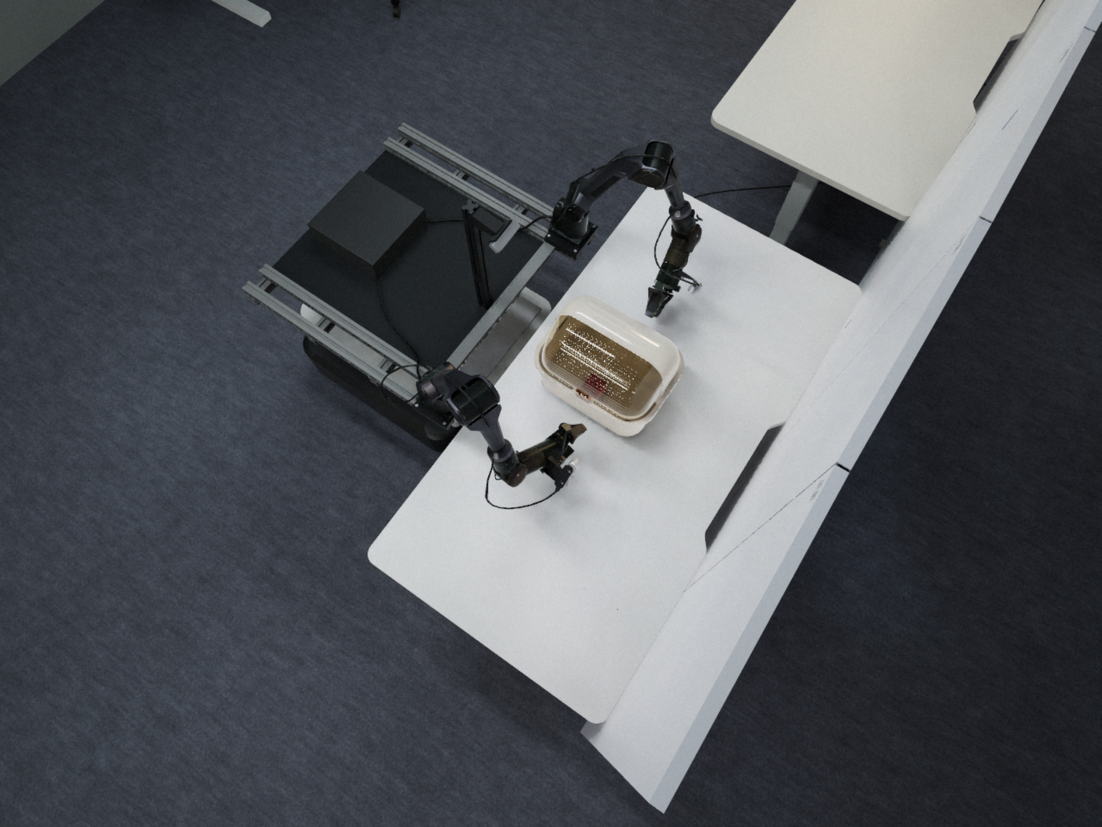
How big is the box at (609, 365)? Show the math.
Real span ≈ 33.4 cm
Endpoints: (550, 328), (664, 400)
Span in the image = √((664 − 550)² + (400 − 328)²) = 135 px
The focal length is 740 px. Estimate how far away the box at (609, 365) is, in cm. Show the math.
Depth = focal length × real span ÷ span in the image = 740 × 33.4 ÷ 135 = 183.1 cm
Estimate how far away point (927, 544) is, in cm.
259.8
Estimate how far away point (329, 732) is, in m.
2.373
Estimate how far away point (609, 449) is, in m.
1.935
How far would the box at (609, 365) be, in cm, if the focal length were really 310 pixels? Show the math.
Depth = focal length × real span ÷ span in the image = 310 × 33.4 ÷ 135 = 76.7 cm
